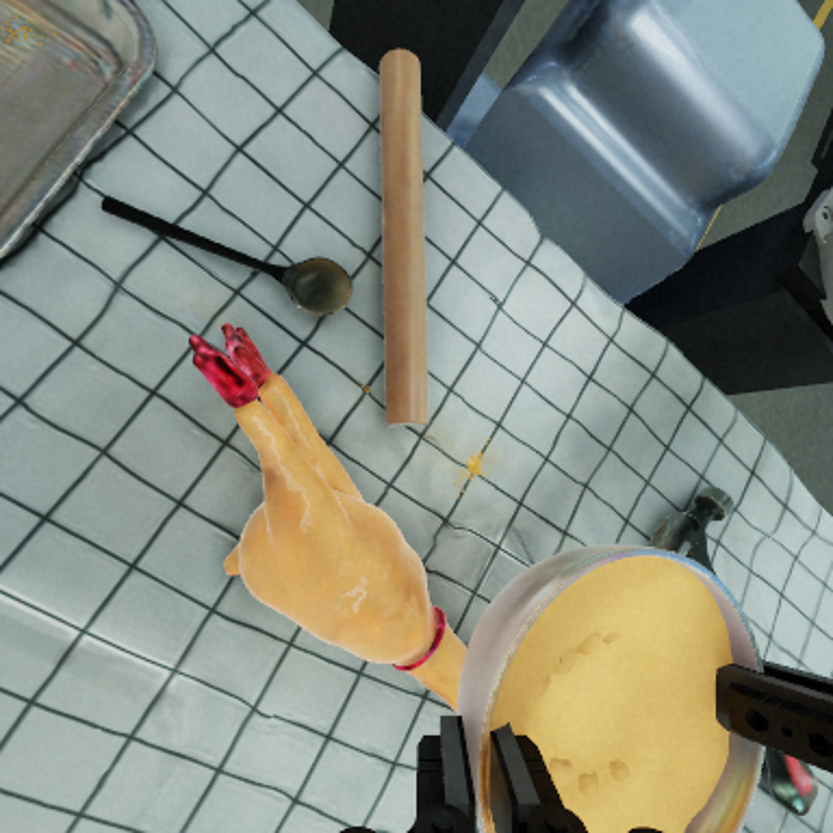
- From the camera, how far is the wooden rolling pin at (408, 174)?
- The camera is 27 centimetres from the wooden rolling pin.
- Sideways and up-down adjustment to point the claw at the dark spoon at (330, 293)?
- 7 centimetres to the left and 19 centimetres up, roughly.
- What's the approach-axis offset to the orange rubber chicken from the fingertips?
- The orange rubber chicken is 6 centimetres ahead.
